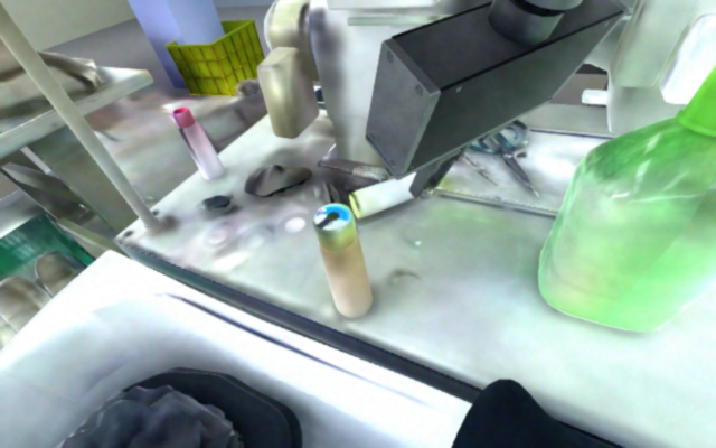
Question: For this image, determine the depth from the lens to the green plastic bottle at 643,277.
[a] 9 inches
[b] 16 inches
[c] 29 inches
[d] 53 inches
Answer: [a]

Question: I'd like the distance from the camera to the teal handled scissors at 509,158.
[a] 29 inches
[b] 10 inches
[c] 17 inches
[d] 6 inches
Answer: [c]

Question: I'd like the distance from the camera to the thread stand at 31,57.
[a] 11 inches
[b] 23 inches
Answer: [a]

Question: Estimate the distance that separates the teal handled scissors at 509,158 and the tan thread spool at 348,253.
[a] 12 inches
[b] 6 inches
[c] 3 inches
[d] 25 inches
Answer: [a]

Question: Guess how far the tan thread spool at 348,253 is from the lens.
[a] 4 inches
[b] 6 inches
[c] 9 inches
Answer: [c]

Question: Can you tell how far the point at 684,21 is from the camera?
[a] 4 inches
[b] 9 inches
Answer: [b]

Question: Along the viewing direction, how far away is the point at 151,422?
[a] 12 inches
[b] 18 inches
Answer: [a]

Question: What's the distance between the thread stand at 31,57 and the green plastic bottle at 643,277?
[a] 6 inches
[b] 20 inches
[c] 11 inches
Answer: [b]

